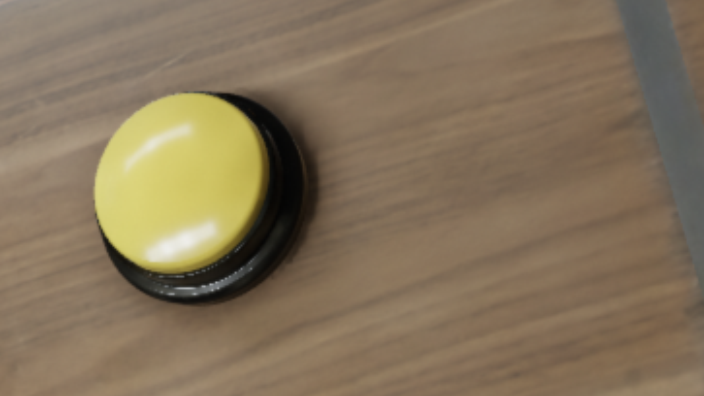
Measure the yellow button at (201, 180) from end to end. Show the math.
Physical span ≈ 8.4 cm
Edge pixels: (201, 91), (201, 306)
Apparent span = 306 - 91 = 215 px
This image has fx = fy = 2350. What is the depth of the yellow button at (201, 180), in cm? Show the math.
Depth = focal length · physical span / apparent span = 2350 · 8.4 / 215 = 91.8 cm
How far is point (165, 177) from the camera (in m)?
0.911
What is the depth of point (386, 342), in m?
0.894
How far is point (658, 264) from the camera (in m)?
0.863
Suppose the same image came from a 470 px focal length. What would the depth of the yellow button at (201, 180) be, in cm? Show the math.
Depth = focal length · physical span / apparent span = 470 · 8.4 / 215 = 18.4 cm
